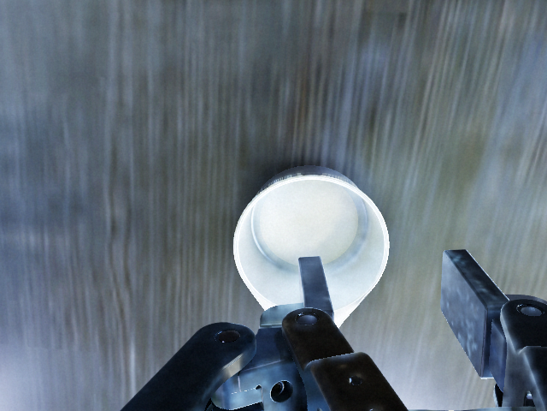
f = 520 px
Measured from the fingertips, the point at <215, 309> is 120 mm away.
In the pointing direction, the distance still to close between the jaws and the point at <71, 235> is 83 mm.
The gripper-frame move from the fingertips to the point at <20, 142> is 152 mm to the left, 29 mm up and 82 mm forward.
To line the gripper up with the point at <71, 235>, it needs to move 135 mm to the left.
